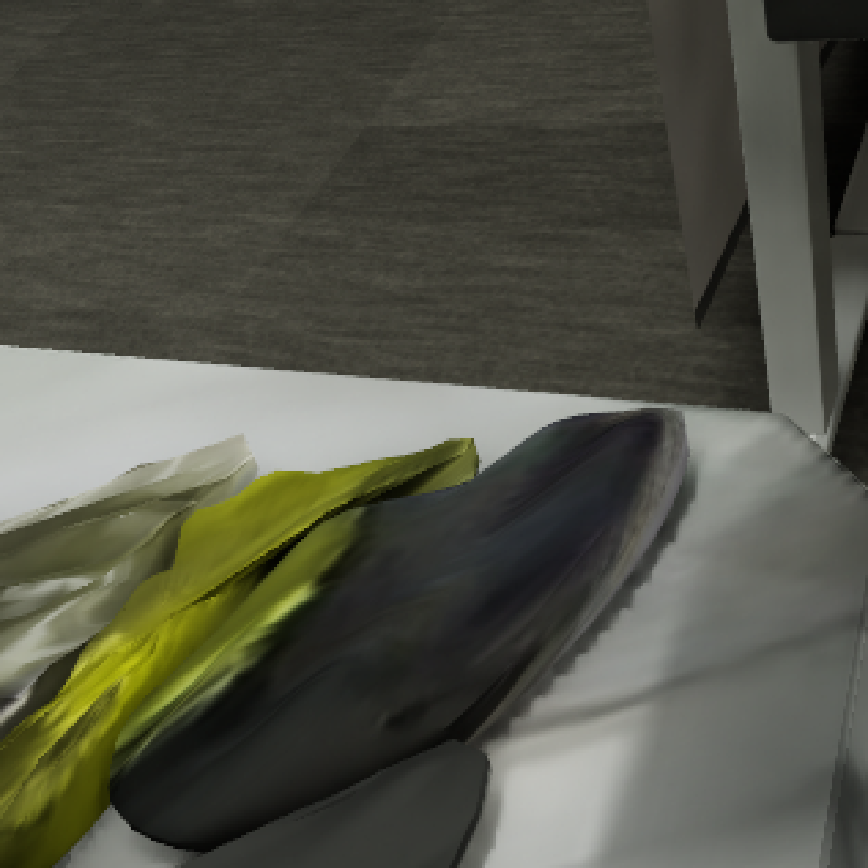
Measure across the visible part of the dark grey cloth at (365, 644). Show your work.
Physical size ≈ 25.9 cm
Endpoints: (115, 751), (667, 516)
Apparent size = √((667 − 115)² + (751 − 516)²) = 600 px
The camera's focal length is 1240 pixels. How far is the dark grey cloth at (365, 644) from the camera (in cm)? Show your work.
Distance = focal length × physical size ÷ apparent size = 1240 × 25.9 ÷ 600 = 53.5 cm
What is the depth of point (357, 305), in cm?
170.7
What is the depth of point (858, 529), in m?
0.531
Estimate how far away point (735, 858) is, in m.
0.444
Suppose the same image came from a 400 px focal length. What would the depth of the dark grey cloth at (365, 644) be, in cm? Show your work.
Distance = focal length × physical size ÷ apparent size = 400 × 25.9 ÷ 600 = 17.3 cm
